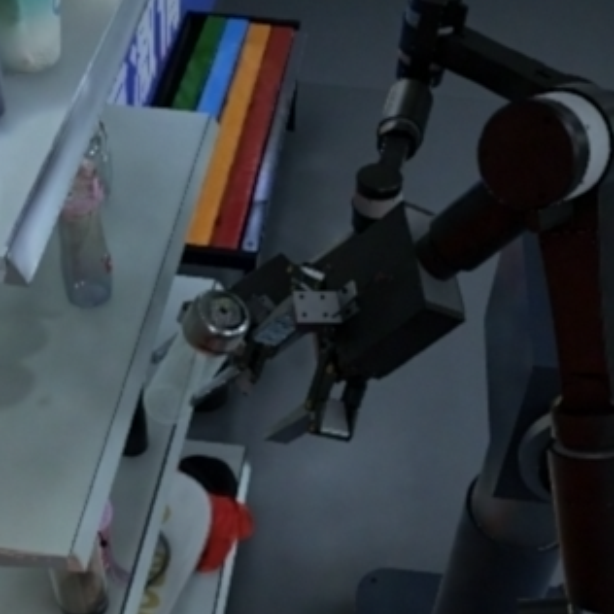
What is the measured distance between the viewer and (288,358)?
2.75 metres

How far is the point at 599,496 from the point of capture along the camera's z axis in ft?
1.92

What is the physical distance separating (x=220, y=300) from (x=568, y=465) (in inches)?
20.24

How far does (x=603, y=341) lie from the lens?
57.7 cm

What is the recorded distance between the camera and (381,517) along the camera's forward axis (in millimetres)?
2381

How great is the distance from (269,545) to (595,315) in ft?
6.03

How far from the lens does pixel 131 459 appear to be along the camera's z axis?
1624 millimetres

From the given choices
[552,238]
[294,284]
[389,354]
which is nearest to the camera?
[552,238]

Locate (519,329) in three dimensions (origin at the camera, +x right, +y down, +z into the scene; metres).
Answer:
(0.235, 0.025, 1.088)

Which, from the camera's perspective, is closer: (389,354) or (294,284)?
(389,354)

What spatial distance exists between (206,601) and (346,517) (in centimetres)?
46.3

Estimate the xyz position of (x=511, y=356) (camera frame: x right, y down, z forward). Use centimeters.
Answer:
(23.2, 5.7, 111.7)

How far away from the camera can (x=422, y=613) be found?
1.90 meters

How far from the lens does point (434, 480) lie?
247.0cm

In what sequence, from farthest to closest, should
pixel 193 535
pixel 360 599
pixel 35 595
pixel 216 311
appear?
1. pixel 193 535
2. pixel 360 599
3. pixel 35 595
4. pixel 216 311

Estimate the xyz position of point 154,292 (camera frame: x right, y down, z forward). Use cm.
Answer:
(-21.3, -1.9, 137.1)

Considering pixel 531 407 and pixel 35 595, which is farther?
pixel 35 595

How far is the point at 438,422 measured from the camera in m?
2.61

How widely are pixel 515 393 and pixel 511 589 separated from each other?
18.48 inches

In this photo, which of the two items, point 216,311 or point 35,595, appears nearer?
point 216,311

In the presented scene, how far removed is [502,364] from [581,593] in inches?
22.83

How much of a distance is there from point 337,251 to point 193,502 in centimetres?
111.8

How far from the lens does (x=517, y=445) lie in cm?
107.7
